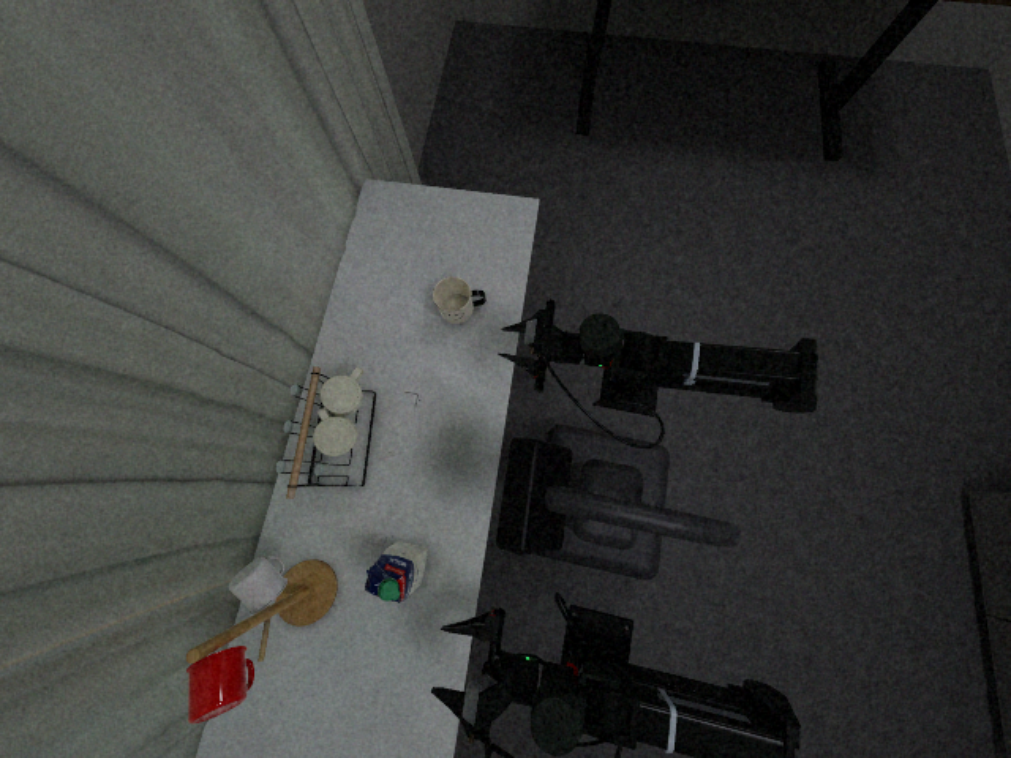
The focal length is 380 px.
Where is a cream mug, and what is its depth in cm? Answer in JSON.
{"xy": [343, 403], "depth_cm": 78.9}
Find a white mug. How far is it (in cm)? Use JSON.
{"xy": [253, 586], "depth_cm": 68.0}
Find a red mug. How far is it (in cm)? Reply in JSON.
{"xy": [210, 686], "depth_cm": 52.7}
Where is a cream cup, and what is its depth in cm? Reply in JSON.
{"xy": [451, 297], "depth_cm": 100.0}
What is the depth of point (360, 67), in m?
1.00
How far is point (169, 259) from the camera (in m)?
0.57
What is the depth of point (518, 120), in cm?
206.9
